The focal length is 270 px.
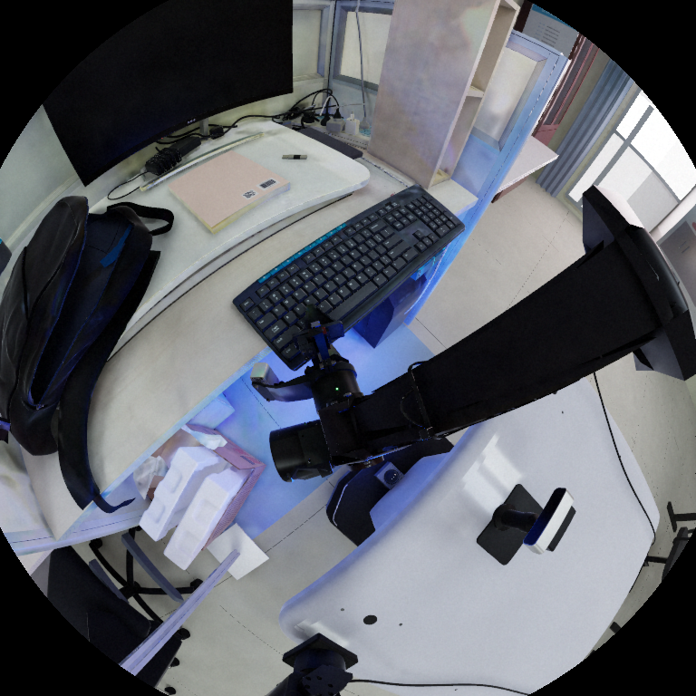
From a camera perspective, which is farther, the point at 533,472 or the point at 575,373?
the point at 533,472

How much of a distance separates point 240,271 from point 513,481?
21.37 inches

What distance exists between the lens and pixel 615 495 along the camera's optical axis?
0.997 feet

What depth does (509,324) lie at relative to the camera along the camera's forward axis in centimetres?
10.7

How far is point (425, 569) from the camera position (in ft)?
0.860

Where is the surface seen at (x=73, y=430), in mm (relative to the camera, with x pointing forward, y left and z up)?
(233, 399, -121)

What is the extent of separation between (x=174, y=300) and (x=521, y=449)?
1.964ft

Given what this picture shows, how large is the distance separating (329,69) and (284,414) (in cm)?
127.8

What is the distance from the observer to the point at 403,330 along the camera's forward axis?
1247mm

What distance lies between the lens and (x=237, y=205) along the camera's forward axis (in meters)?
0.368

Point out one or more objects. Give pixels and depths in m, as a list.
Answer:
- black keyboard [396,251]: 0.434 m
- chair [166,590]: 0.442 m
- carton [236,460]: 0.722 m
- book [204,189]: 0.380 m

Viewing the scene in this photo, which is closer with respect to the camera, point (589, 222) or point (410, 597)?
point (589, 222)

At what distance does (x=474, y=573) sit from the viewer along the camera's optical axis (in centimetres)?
25.9

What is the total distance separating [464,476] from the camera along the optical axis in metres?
0.317

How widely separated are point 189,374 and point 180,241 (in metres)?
0.215

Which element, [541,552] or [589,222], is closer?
[589,222]

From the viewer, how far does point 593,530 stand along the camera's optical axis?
277mm

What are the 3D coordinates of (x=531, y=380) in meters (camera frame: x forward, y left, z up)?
(0.100, -0.081, -0.014)
